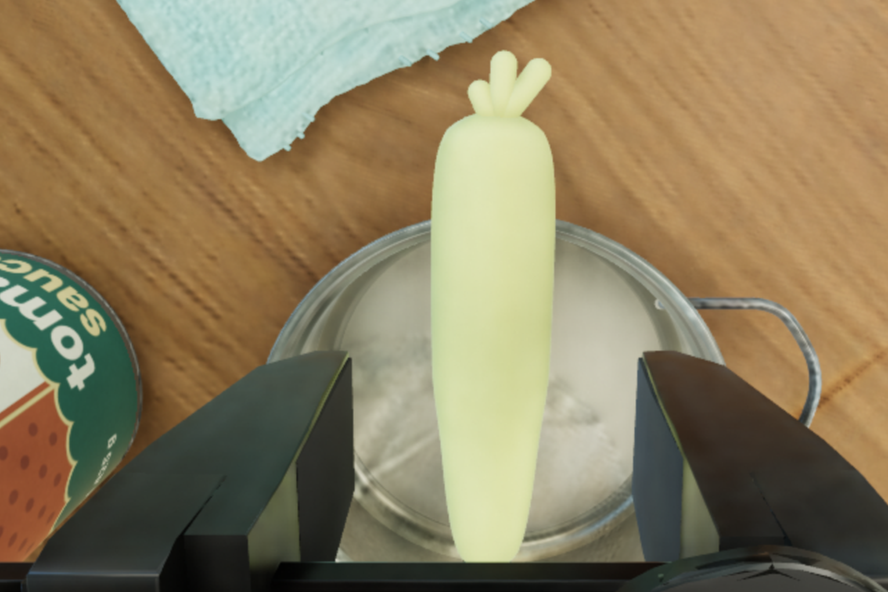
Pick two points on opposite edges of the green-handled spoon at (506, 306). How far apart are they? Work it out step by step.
Physical size ~ 2.2 cm
Edges: (430, 306), (552, 306)
Size in pixels = 552 - 430 = 122 px
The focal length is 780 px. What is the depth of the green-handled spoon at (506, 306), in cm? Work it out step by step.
Distance = focal length * physical size / size in pixels = 780 * 2.2 / 122 = 14.1 cm
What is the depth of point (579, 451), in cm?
19.2
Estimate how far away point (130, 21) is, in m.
0.173
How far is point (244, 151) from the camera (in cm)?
17.9
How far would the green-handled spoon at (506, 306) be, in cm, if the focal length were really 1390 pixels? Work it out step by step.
Distance = focal length * physical size / size in pixels = 1390 * 2.2 / 122 = 25.1 cm
